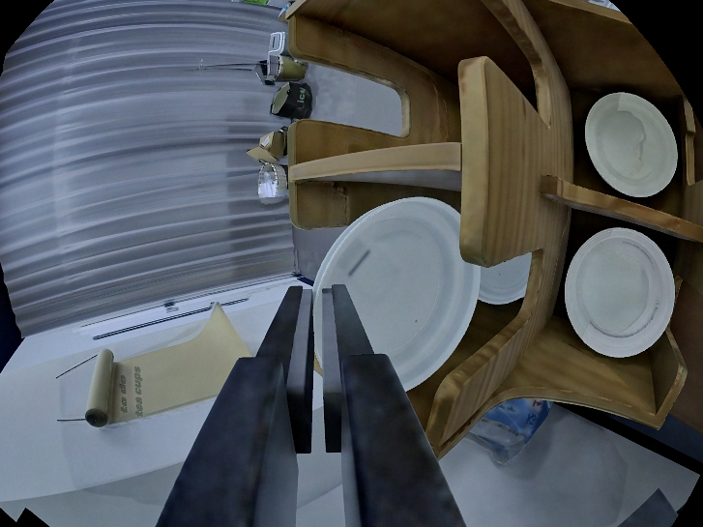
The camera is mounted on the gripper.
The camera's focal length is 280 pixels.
What does the arm have to do, in the gripper's frame, to bring its fingertips to the lid at (609,278)?

right 8 inches, then up 0 inches, then forward 2 inches

